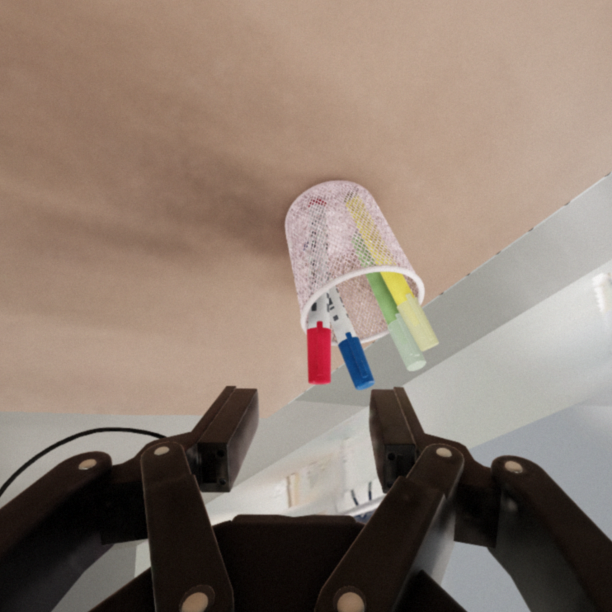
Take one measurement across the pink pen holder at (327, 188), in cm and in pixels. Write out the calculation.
True size ≈ 12.6 cm
Edges: (298, 196), (381, 337)
Size in the image = sqrt((381 - 298)^2 + (337 - 196)^2) = 164 px
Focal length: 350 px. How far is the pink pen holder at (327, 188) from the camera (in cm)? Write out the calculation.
Depth = focal length * true size / size in the image = 350 * 12.6 / 164 = 26.9 cm
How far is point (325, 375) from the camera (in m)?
0.226
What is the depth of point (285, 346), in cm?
44.3
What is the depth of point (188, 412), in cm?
53.0
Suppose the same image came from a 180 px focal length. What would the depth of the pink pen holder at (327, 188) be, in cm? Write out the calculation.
Depth = focal length * true size / size in the image = 180 * 12.6 / 164 = 13.8 cm
